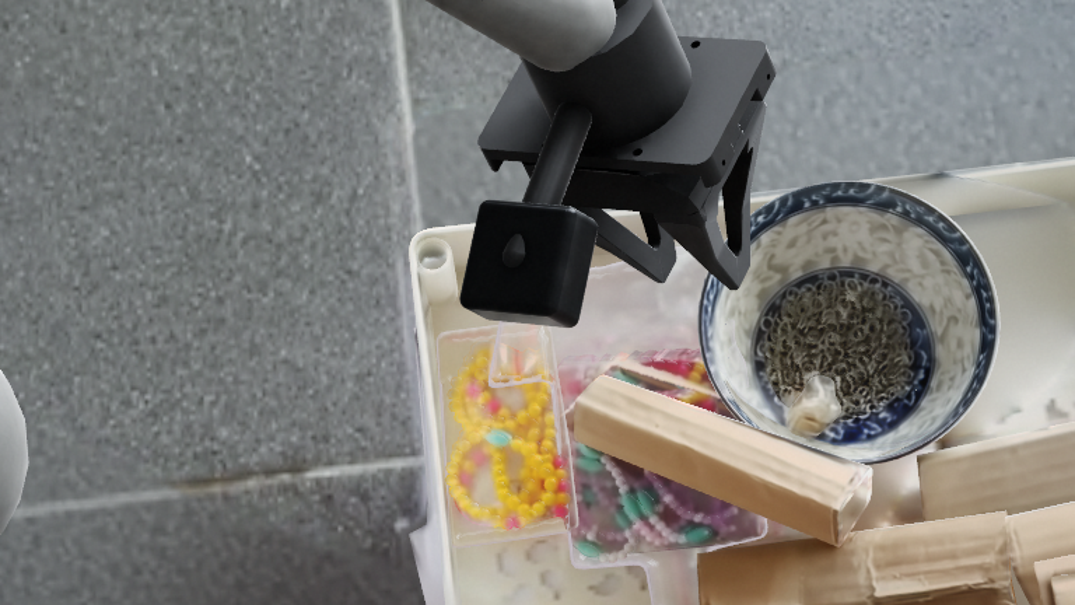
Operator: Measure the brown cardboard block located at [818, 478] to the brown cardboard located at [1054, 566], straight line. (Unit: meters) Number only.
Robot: 0.1
